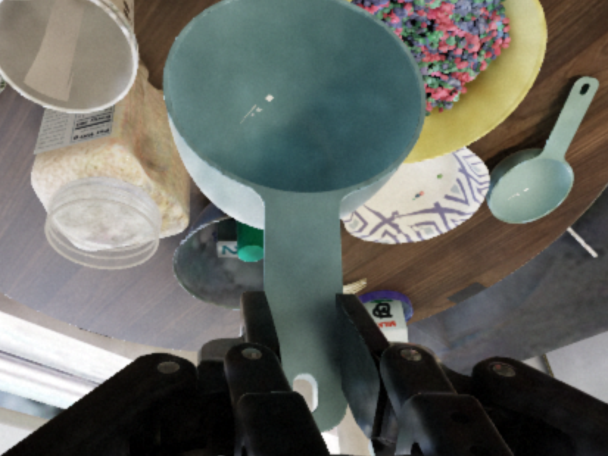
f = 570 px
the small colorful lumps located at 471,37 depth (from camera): 46.5 cm
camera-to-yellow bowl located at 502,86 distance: 48.0 cm
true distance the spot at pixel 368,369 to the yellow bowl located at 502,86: 39.9 cm
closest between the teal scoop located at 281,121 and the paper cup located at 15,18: The teal scoop
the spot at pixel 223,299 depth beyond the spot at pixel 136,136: 24.6 cm
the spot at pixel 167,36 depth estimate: 46.5 cm
